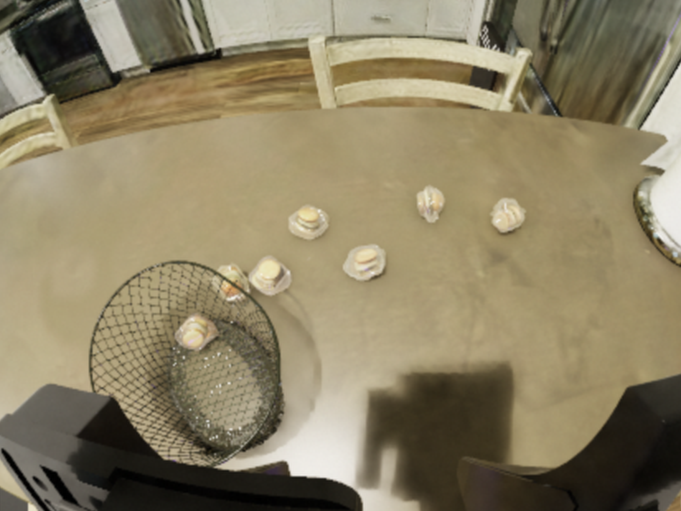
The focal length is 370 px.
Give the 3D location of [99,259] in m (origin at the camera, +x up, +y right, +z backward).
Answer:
(-0.004, -0.357, -0.463)

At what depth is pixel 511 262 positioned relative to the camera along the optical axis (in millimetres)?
416

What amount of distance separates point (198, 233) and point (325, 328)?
22.0cm

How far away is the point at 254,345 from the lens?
0.390m

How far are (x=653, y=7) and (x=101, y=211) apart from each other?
1100 millimetres

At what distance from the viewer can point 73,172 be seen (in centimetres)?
56.9

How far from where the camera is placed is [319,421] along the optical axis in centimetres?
34.5

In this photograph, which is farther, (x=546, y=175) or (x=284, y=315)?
(x=546, y=175)

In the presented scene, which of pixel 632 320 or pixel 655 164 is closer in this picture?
pixel 632 320

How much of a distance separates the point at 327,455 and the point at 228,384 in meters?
0.130

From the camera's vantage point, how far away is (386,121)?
1.813ft

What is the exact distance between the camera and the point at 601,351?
1.143 feet

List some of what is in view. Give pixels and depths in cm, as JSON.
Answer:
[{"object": "clear packet", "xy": [274, 277], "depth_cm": 39.8}, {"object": "light wooden chair", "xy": [380, 89], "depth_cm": 75.2}, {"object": "black basket", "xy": [269, 378], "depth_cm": 36.7}]

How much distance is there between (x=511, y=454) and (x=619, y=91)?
804mm

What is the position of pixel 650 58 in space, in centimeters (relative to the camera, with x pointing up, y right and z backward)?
(41.6, 62.4, -48.1)

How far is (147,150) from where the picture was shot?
22.34 inches

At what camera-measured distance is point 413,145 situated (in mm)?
522

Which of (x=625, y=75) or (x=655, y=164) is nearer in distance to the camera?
(x=655, y=164)
